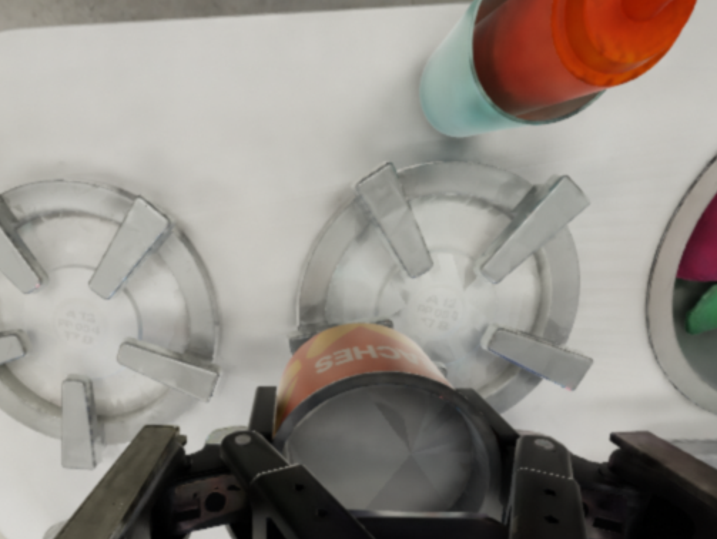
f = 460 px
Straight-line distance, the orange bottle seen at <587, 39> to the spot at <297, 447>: 0.126 m.
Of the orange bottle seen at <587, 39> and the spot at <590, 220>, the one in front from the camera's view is the orange bottle seen at <587, 39>.
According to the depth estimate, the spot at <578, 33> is 0.137 m from the camera.
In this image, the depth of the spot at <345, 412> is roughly 0.129 m.
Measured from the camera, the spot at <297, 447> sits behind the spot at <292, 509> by 0.052 m.
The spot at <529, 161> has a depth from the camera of 0.237 m.
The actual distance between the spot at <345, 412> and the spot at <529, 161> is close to 0.156 m.
